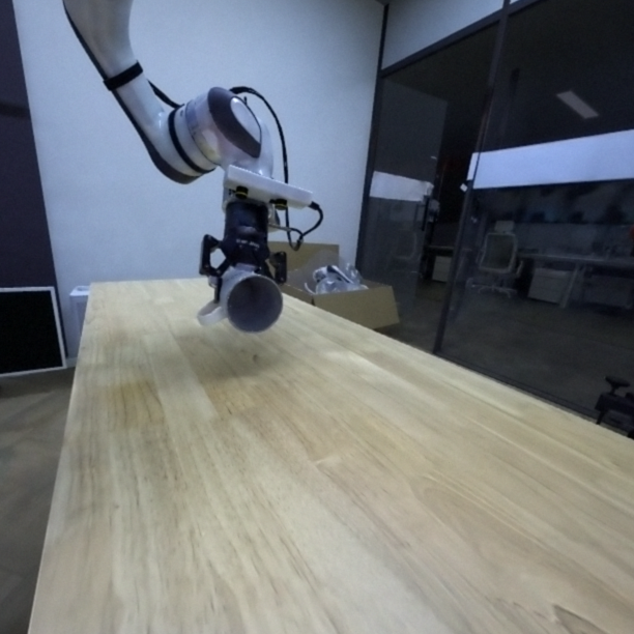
How far from the camera would you say the white mug @ 242,289 is?
1: 108 centimeters
2: 50 centimeters
2
The surface at 59,13 or the surface at 84,520, farther from camera?
1: the surface at 59,13
2: the surface at 84,520
1
Which sits closer to the camera, the surface at 290,520 or the surface at 63,295, in this frame?
1: the surface at 63,295
2: the surface at 290,520
2
From the camera's viewpoint, is the surface at 86,403 closer in than the surface at 73,306?
1: Yes
2: No
1
What is the true 3D distance from the white mug @ 242,289 to the surface at 63,295?
1: 167 centimeters
2: 81 centimeters
1
The surface at 59,13 is how far from the surface at 347,466?
1: 222 centimeters
2: 476 centimeters
1
The surface at 290,520 is how far from the surface at 84,520?
1: 14 centimeters
2: 30 centimeters
1
